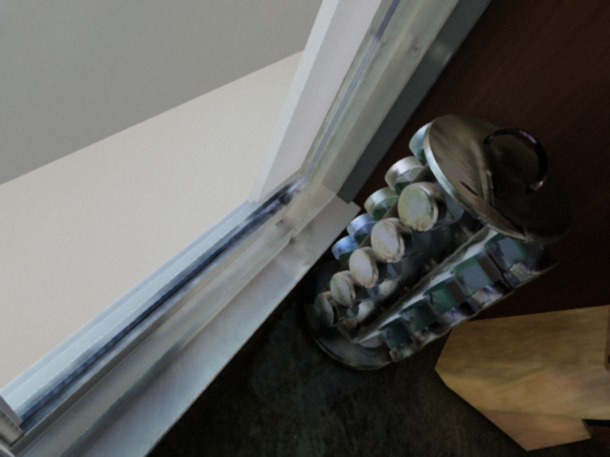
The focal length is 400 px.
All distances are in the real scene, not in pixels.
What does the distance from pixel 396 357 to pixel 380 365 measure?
5.2cm

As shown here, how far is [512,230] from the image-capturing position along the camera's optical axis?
33.5 centimetres

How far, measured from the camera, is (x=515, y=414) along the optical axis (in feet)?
1.854

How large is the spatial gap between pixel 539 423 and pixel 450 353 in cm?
14.0

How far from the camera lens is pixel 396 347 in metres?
0.531

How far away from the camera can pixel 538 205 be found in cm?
36.6

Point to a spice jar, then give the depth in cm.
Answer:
[399,246], 39.5 cm

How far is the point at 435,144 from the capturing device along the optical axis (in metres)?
0.371

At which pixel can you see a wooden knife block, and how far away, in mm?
(538,407), 531 mm

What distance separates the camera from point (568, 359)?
0.476 meters

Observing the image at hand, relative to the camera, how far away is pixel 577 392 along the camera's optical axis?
0.482 metres

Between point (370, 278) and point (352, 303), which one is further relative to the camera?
point (352, 303)

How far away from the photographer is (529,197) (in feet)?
1.204

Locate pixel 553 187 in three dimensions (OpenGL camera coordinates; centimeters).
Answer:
(24.8, 4.1, -40.0)

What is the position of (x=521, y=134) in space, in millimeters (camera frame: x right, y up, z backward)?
(196, 85, -362)

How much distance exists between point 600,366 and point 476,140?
0.293 meters

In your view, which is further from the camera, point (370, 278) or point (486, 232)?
point (370, 278)

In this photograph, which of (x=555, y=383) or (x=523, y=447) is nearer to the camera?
(x=555, y=383)

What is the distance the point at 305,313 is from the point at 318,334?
0.117 feet
